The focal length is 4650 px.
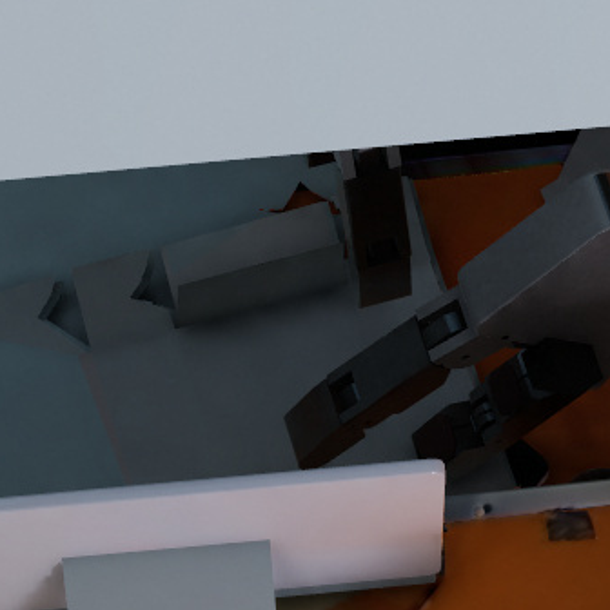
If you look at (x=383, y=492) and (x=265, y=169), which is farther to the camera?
(x=265, y=169)

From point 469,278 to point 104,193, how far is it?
375 millimetres

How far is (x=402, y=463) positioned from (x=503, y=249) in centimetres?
34.0

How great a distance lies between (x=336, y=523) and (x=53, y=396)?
518 mm

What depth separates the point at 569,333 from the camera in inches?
107.89

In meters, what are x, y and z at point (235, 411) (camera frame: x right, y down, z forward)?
(-0.044, 0.067, 2.918)

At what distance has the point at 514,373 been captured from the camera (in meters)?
2.829

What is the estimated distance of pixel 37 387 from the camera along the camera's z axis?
9.592ft

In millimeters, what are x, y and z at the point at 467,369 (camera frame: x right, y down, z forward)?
(103, 41, 2932)

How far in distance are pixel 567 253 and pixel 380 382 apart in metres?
0.165

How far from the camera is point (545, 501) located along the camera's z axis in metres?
2.568

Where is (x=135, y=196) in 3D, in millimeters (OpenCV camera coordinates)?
(-110, -70, 3000)

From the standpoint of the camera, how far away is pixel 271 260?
116.37 inches

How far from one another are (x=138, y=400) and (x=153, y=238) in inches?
4.76

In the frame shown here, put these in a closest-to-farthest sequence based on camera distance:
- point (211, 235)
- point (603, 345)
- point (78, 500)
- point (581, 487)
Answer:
point (78, 500)
point (581, 487)
point (603, 345)
point (211, 235)

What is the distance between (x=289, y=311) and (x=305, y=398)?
0.520ft

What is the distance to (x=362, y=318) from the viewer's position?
2.946m

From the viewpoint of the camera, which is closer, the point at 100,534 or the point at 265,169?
the point at 100,534

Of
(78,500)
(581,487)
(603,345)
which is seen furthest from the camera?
(603,345)

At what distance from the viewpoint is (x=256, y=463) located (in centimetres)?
290.1

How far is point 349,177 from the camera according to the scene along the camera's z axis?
2.761 metres

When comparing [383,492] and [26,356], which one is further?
[26,356]

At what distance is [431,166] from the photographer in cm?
301.3
